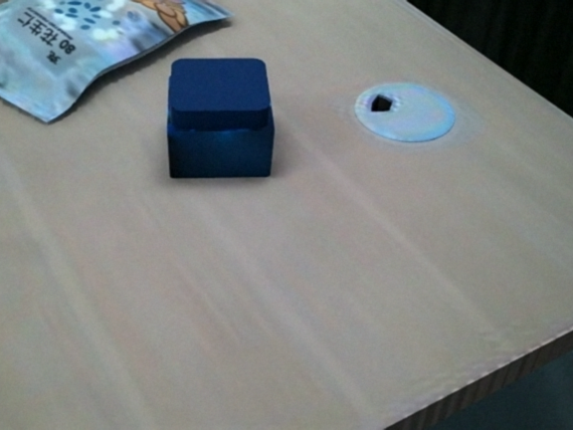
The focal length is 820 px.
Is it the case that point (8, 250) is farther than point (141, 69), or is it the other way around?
point (141, 69)

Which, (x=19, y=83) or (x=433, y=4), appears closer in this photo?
(x=19, y=83)

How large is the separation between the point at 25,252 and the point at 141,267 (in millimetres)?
67

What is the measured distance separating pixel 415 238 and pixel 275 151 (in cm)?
11.3

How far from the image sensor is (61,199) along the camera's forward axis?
19.30 inches

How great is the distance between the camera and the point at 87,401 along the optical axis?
38.6cm

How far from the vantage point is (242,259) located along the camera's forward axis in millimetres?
461

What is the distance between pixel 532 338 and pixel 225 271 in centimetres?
16.7

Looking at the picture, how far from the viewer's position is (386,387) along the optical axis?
40.1cm

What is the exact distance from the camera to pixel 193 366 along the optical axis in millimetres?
404

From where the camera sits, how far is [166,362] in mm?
405

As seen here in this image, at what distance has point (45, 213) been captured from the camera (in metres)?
0.48

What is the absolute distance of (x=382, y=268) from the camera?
46.1cm

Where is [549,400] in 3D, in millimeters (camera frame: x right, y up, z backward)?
(400, -282, -1252)

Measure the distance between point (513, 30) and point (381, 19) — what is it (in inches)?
22.22

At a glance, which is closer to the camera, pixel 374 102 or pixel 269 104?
pixel 269 104

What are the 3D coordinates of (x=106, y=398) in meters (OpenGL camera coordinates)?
(-0.085, -0.087, -0.388)

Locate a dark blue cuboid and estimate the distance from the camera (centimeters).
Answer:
(210, 134), 48.9 centimeters
